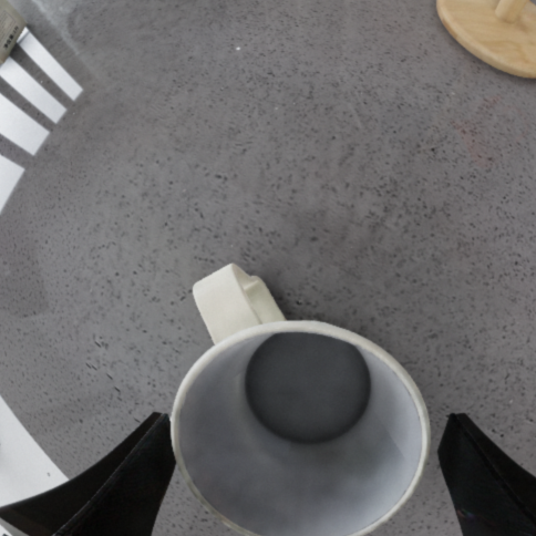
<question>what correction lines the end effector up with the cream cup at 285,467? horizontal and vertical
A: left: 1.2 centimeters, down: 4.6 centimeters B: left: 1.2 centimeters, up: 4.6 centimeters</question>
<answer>A</answer>
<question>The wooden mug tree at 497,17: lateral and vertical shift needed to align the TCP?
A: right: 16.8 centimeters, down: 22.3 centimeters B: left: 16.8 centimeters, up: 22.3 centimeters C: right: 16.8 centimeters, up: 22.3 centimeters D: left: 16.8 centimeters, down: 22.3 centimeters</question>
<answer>C</answer>
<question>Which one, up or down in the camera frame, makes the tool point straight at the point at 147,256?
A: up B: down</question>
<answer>A</answer>
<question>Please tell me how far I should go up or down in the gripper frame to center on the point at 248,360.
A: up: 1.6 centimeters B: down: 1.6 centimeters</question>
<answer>B</answer>
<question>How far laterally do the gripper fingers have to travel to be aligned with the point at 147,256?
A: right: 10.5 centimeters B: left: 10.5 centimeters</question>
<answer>B</answer>
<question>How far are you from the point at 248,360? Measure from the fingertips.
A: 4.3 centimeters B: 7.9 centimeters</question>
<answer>B</answer>
